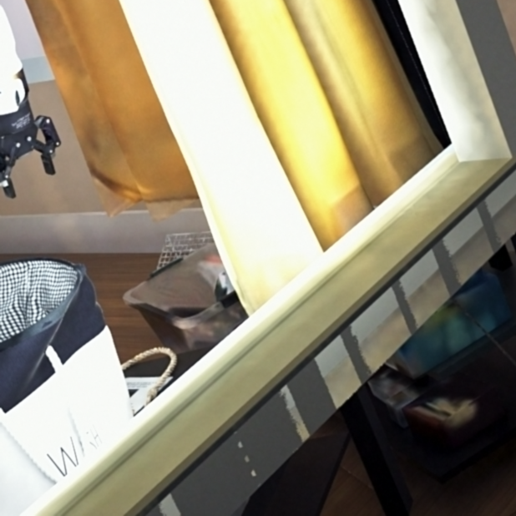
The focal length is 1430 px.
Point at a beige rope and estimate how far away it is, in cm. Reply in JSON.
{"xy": [174, 358], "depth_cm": 293.2}
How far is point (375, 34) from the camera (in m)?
2.468
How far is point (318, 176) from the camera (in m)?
2.358
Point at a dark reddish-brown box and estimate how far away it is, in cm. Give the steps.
Location: (442, 422)
Edges: (415, 436), (492, 385)
Size in the image = √((492 - 415)² + (436 - 385)²) = 92 px
Actual size ≈ 19.9 cm
Depth = focal length · actual size / size in the image = 1430 · 19.9 / 92 = 309.3 cm
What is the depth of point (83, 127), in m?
4.325
